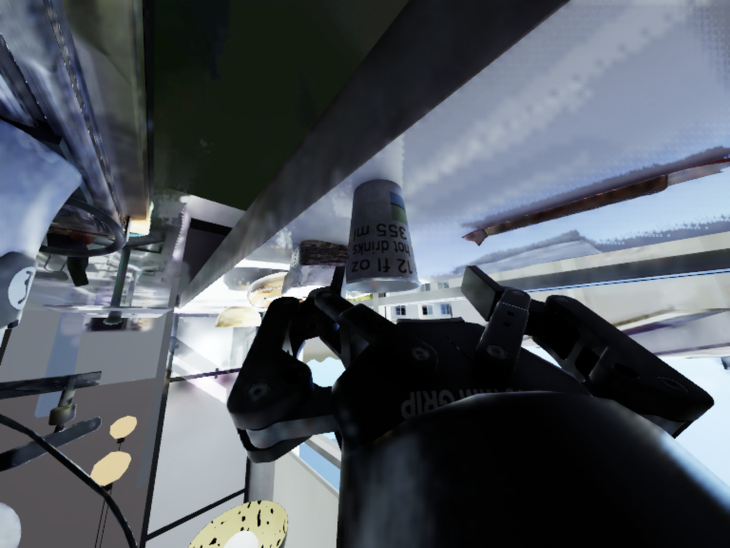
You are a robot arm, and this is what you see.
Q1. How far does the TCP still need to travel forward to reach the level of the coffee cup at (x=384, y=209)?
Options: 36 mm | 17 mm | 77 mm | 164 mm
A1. 77 mm

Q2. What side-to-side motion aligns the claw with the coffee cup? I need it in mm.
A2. Left: 7 mm.

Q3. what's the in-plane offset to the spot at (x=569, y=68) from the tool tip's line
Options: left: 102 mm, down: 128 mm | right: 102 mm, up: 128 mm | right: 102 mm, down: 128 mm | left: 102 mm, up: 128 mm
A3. right: 102 mm, up: 128 mm

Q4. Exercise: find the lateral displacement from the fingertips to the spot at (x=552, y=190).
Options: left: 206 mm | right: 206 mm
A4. right: 206 mm

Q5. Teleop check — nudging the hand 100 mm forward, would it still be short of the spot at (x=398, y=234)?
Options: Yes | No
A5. No

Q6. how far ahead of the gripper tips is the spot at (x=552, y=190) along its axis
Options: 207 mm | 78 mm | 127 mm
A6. 127 mm

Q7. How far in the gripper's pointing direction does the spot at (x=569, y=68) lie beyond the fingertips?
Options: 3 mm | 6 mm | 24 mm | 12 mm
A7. 24 mm

